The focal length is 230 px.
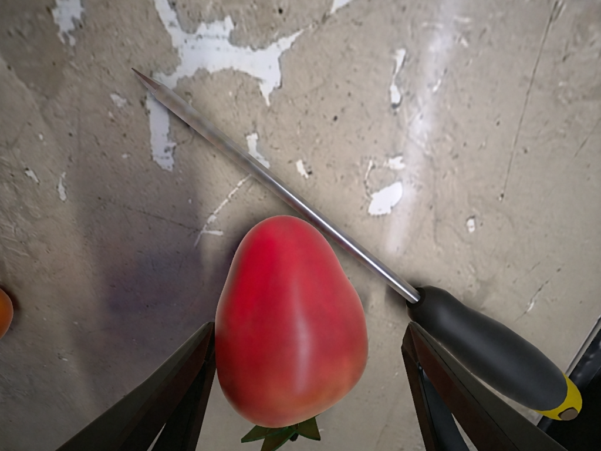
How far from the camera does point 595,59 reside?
0.085m

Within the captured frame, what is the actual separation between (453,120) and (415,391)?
0.345 feet

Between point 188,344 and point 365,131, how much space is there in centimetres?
10.5

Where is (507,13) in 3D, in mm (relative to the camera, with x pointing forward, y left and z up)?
(81, -72, 73)

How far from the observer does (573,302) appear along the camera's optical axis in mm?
121

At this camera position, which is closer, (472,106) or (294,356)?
(294,356)

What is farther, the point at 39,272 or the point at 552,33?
the point at 39,272

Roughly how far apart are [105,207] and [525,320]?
219mm

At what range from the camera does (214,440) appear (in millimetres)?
164

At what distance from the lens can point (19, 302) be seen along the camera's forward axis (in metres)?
0.125

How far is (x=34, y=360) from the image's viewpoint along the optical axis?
0.140 meters

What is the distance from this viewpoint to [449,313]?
0.322ft

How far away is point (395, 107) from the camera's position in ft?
0.299

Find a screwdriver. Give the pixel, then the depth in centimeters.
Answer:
(494, 357), 10.0 centimeters

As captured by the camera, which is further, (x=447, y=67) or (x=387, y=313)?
(x=387, y=313)

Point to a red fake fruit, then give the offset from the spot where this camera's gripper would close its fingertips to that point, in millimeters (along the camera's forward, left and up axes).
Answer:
(303, 333), offset (-31, 3, 15)

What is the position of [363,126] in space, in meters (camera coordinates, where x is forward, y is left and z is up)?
(0.094, -0.025, 0.040)

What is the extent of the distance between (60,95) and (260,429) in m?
0.149

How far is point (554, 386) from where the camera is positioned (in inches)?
4.05
